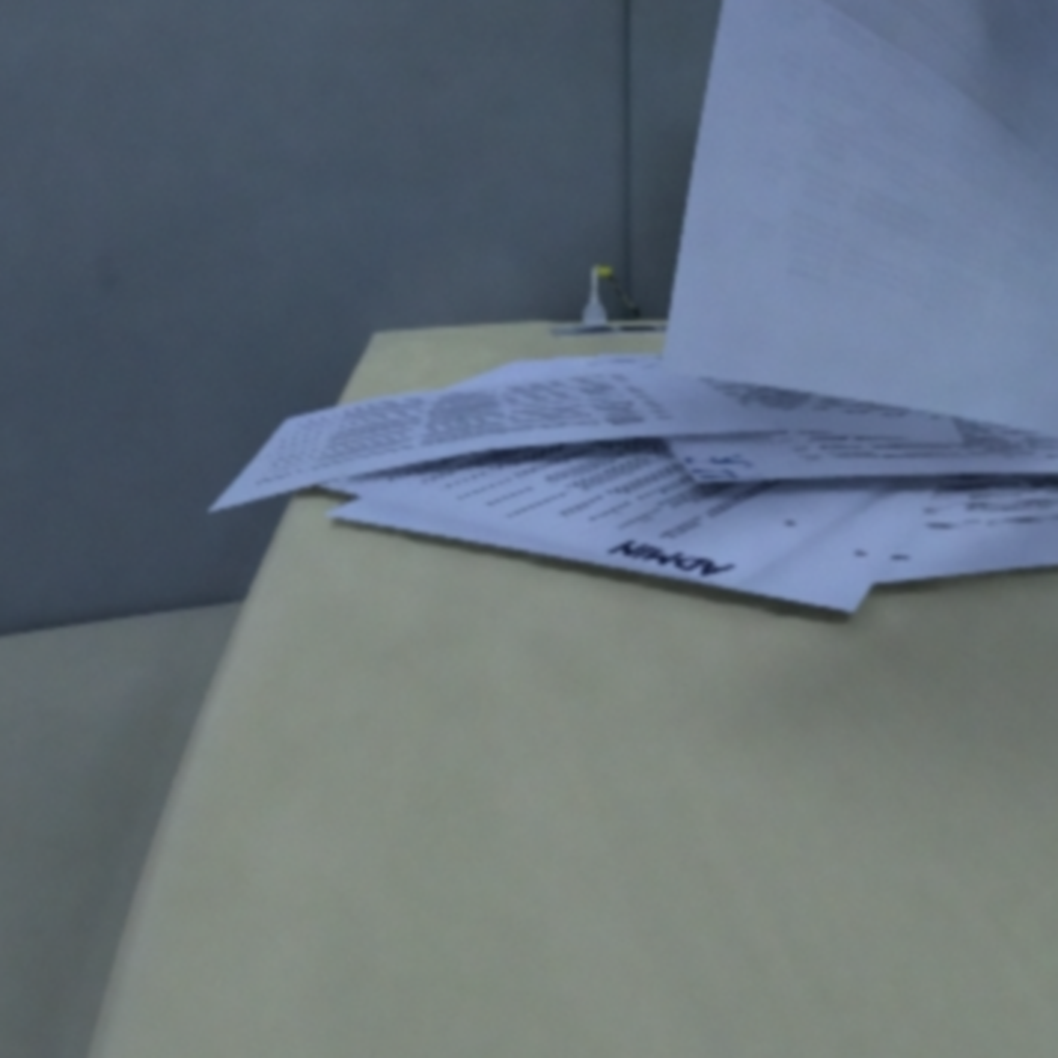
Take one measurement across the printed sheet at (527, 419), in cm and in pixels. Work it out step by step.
True size ≈ 26.5 cm
Edge pixels: (252, 459), (721, 392)
Size in the image = √((721 - 252)² + (459 - 392)²) = 474 px
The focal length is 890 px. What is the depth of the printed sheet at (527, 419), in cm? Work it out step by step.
Depth = focal length · true size / size in the image = 890 · 26.5 / 474 = 49.8 cm
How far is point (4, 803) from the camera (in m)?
0.662
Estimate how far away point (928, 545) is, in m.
0.299
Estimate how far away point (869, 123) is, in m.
0.209
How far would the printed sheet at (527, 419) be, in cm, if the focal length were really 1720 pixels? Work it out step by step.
Depth = focal length · true size / size in the image = 1720 · 26.5 / 474 = 96.2 cm
